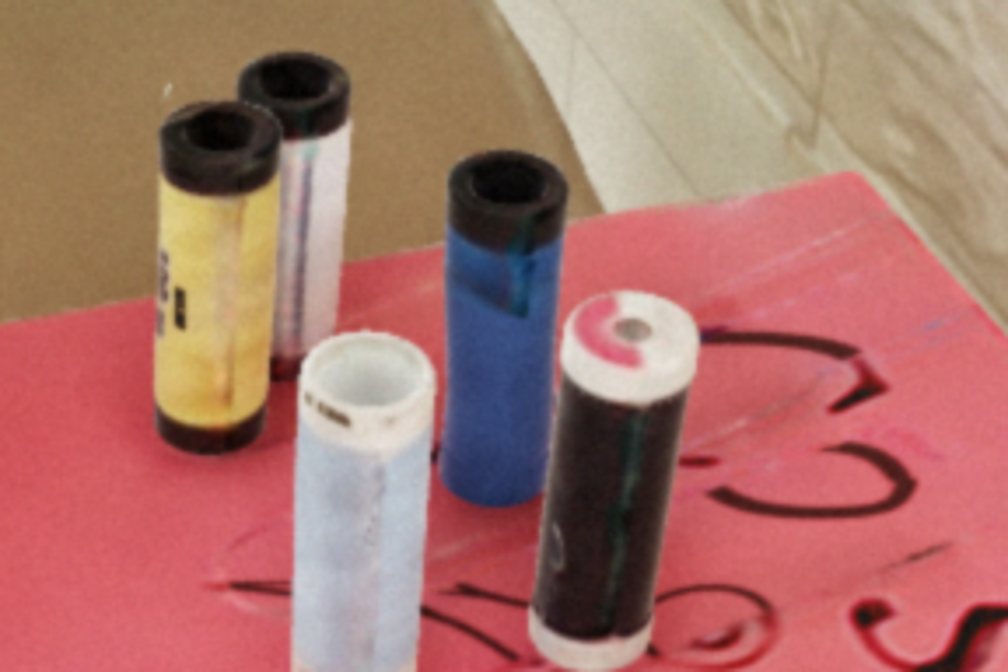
[request] To pick up the yellow thread spool at (229, 376), how wide is it across in m? Number only.
[reply] 0.018
[request] How broad is the black thread spool at (624, 421) in m? Number only.
[reply] 0.018
[request] Figure out the length of the yellow thread spool at (229, 376). Give it in m. Number only.
[reply] 0.059
[request] How far apart are the dark blue thread spool at (502, 407) and the light blue thread spool at (355, 460) in real space, point to point in m? Number only.
[reply] 0.058
